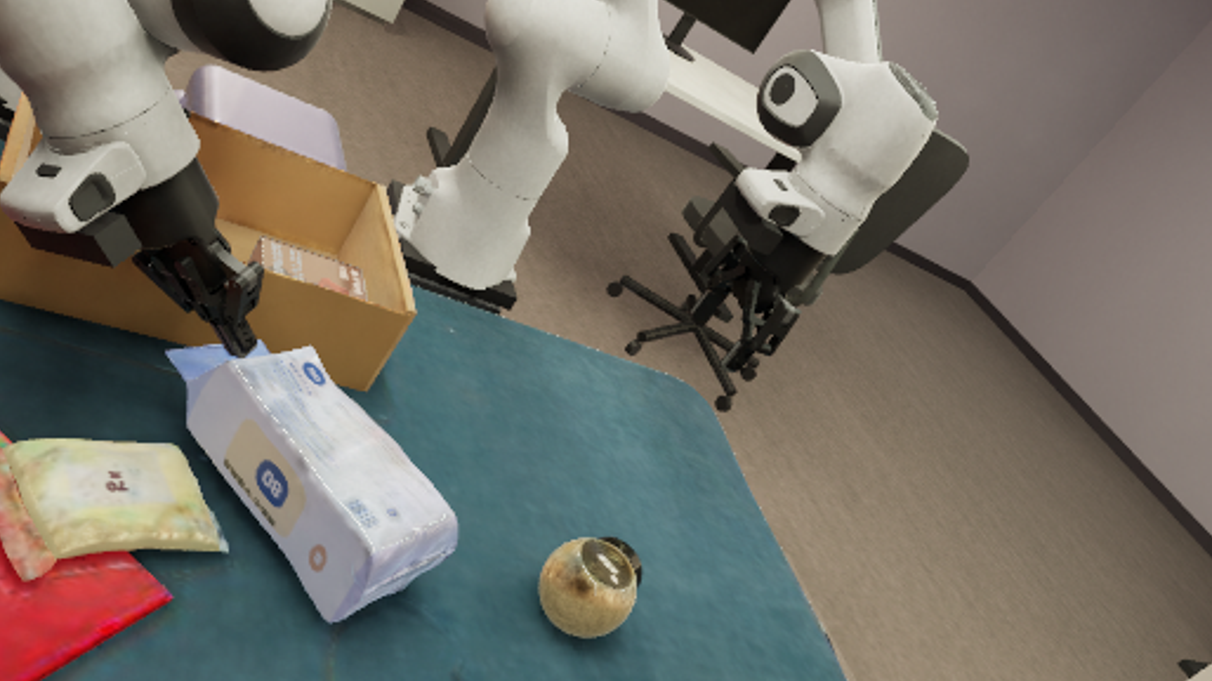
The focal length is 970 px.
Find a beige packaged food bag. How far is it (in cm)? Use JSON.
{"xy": [156, 479], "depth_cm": 74.8}
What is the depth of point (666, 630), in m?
1.009
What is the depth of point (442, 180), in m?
1.286
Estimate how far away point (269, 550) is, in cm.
79.7
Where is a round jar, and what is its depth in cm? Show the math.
Pixel: (588, 590)
Edge pixels: (554, 553), (622, 622)
Apparent size = √((622 − 554)² + (622 − 553)²) = 97 px
Actual size ≈ 9.0 cm
Depth = focal length × actual size ÷ apparent size = 970 × 9.0 ÷ 97 = 90.0 cm
